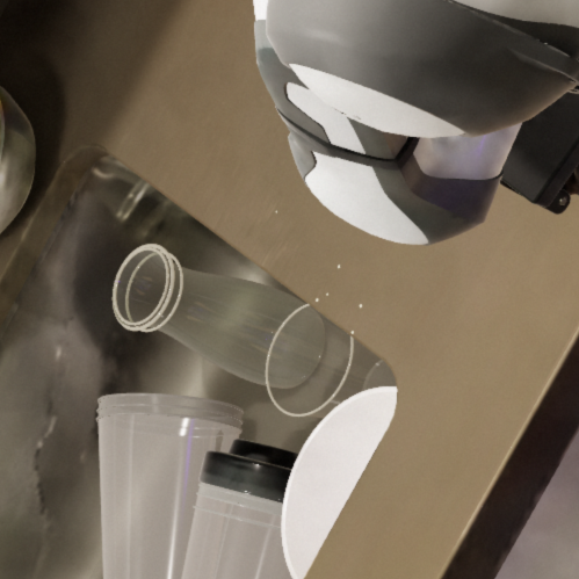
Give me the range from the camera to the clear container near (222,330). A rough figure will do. About 2.3 m
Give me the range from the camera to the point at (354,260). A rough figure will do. About 2.1 m
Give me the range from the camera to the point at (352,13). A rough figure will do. About 1.2 m
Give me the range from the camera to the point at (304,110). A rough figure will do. About 1.5 m
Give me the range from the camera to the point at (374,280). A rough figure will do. About 2.1 m
